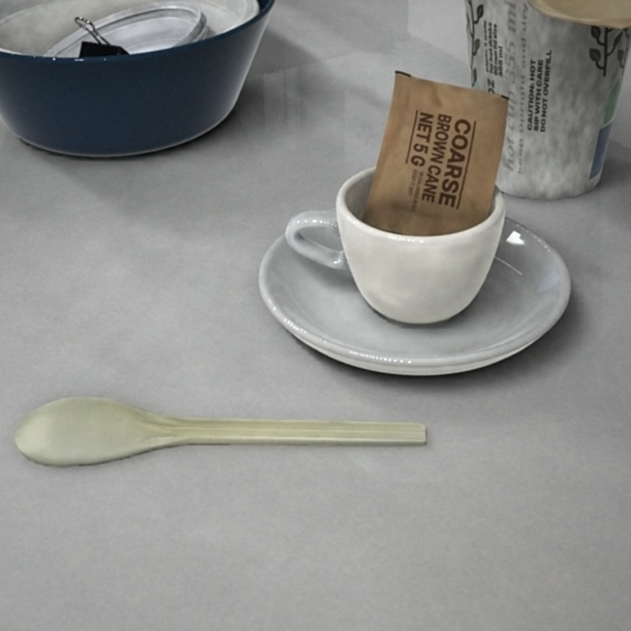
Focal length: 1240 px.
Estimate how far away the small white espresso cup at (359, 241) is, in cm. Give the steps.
Actual size: about 8.0 cm
Edges: (286, 230), (492, 261)
Apparent size = sqrt((492 - 286)^2 + (261 - 230)^2) = 208 px
Depth = focal length * actual size / apparent size = 1240 * 8.0 / 208 = 47.7 cm
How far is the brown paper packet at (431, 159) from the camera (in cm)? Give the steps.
Actual size: about 4.6 cm
Edges: (380, 148), (496, 174)
Apparent size = sqrt((496 - 380)^2 + (174 - 148)^2) = 119 px
Depth = focal length * actual size / apparent size = 1240 * 4.6 / 119 = 47.9 cm
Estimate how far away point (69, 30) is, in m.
0.71
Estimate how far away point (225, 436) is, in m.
0.43
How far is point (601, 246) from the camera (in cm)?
54.3
